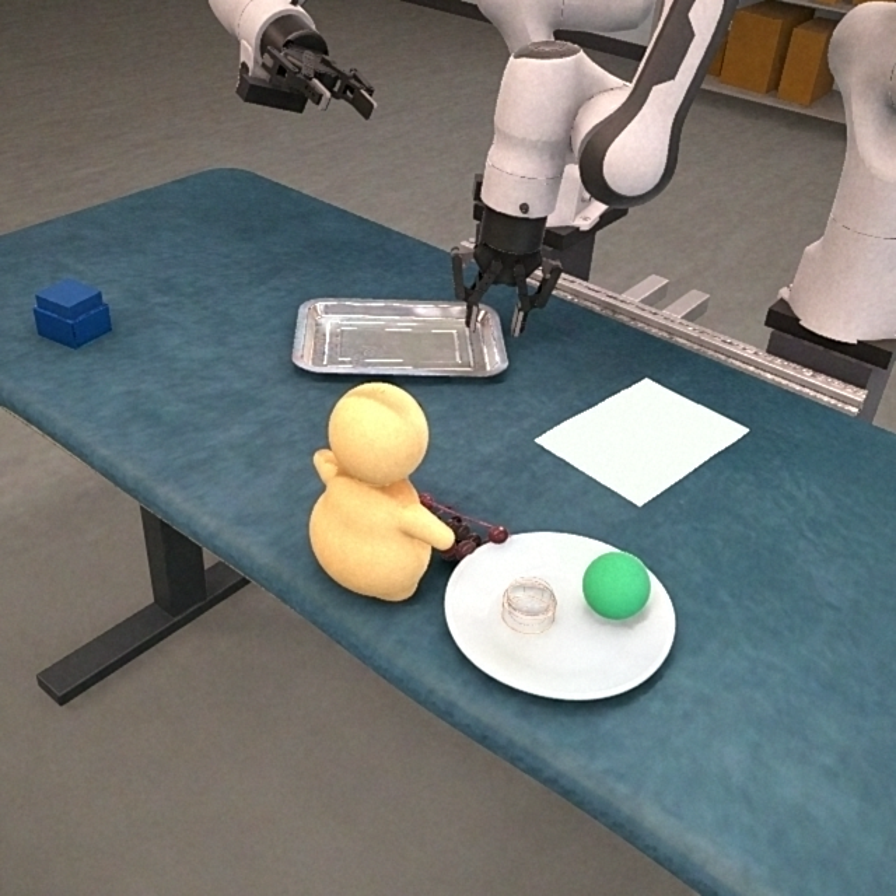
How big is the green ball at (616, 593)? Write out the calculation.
Actual span ≈ 6.0 cm
Edges: (616, 551), (616, 620)
Span in the image = 620 - 551 = 69 px
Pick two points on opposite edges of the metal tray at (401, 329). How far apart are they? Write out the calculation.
Actual span ≈ 26.0 cm
Edges: (295, 335), (503, 340)
Span in the image = √((503 - 295)² + (340 - 335)²) = 208 px
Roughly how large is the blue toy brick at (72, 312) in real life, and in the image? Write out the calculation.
Actual span ≈ 8.9 cm
Edges: (37, 331), (102, 298)
Span in the image = √((102 - 37)² + (331 - 298)²) = 73 px
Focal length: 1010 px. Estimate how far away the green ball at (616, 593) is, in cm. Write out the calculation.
Depth = focal length · actual span / span in the image = 1010 · 6.0 / 69 = 87.8 cm
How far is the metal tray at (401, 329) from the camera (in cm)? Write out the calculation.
Depth = focal length · actual span / span in the image = 1010 · 26.0 / 208 = 126.2 cm
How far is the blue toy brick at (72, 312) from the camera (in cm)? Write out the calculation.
Depth = focal length · actual span / span in the image = 1010 · 8.9 / 73 = 123.1 cm
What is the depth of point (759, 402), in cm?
122.7
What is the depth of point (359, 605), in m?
0.909
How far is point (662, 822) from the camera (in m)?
0.747
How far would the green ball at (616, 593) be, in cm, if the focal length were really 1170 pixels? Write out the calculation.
Depth = focal length · actual span / span in the image = 1170 · 6.0 / 69 = 101.7 cm
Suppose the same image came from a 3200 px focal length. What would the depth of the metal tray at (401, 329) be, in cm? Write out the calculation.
Depth = focal length · actual span / span in the image = 3200 · 26.0 / 208 = 400.0 cm
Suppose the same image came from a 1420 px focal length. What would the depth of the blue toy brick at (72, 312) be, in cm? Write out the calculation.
Depth = focal length · actual span / span in the image = 1420 · 8.9 / 73 = 173.1 cm
